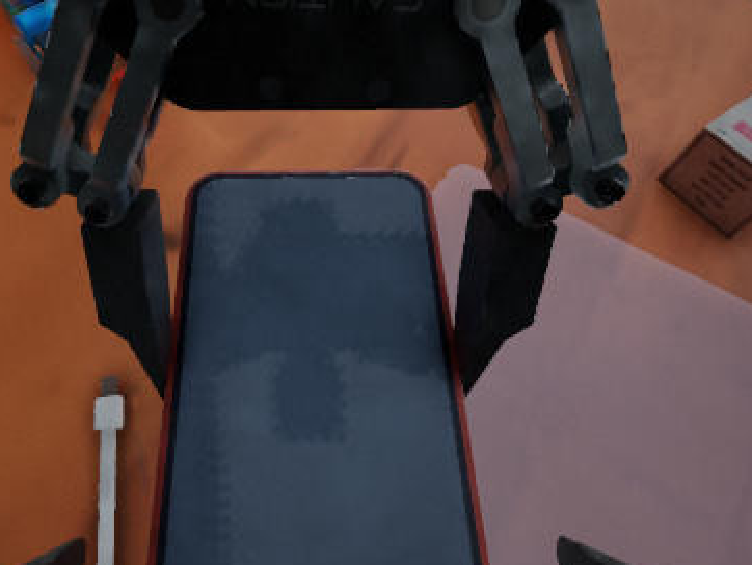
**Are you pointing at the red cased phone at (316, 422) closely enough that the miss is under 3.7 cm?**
yes

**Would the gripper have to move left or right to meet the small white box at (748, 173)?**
right

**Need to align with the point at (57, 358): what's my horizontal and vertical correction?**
left: 10.6 cm; up: 1.6 cm

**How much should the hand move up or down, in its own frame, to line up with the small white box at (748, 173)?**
up: 9.5 cm

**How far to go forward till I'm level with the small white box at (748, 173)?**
about 11.7 cm

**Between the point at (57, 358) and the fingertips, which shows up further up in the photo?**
the point at (57, 358)

